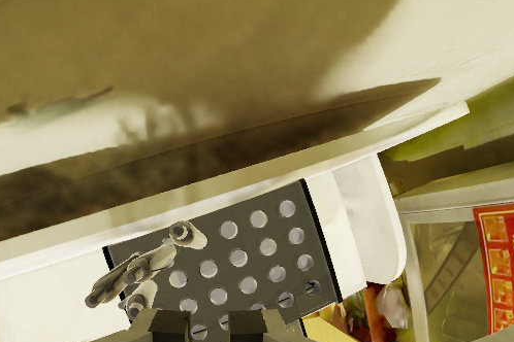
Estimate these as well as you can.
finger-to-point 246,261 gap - 11 cm
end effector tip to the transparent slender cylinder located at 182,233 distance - 3 cm
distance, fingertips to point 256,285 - 11 cm
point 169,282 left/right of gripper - left
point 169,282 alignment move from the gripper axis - left: 3 cm, down: 2 cm
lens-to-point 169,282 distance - 18 cm
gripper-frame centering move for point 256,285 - right: 3 cm, down: 2 cm
